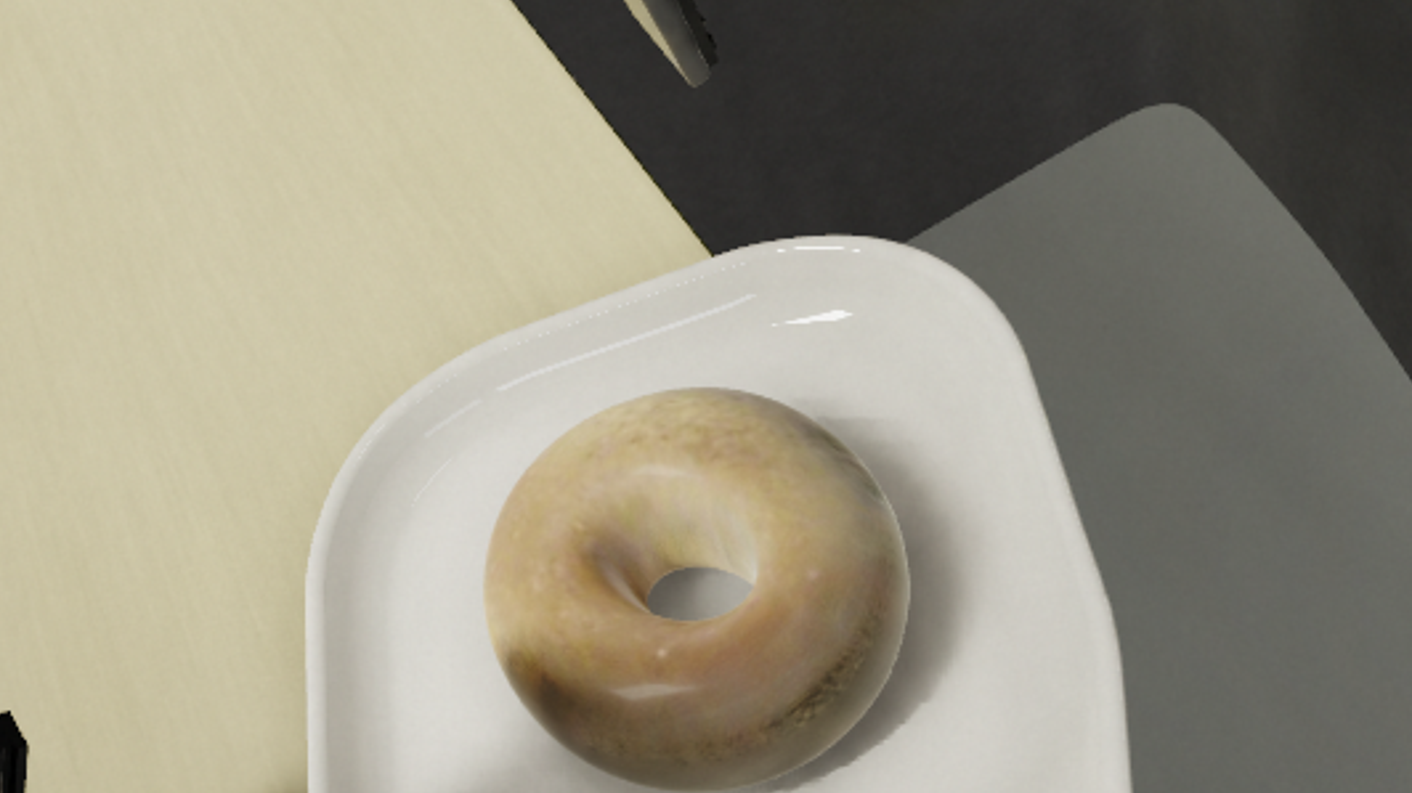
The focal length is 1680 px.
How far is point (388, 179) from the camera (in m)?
0.429
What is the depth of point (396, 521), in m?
0.351
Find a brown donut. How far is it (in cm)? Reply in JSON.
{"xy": [744, 505], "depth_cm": 28.7}
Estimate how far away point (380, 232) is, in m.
0.420
